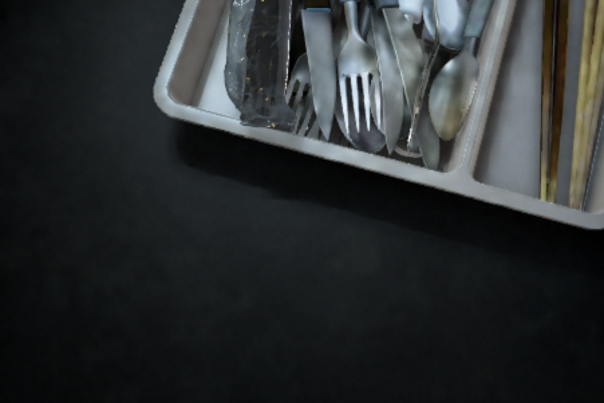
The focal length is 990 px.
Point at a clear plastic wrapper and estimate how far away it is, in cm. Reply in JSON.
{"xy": [245, 85], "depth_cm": 59.4}
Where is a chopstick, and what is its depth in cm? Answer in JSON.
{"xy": [564, 31], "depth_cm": 65.6}
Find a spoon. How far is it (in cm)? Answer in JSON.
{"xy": [445, 114], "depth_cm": 61.5}
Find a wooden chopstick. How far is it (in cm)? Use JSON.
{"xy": [545, 147], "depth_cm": 63.4}
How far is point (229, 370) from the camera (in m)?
0.589
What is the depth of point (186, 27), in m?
0.601
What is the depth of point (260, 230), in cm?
61.4
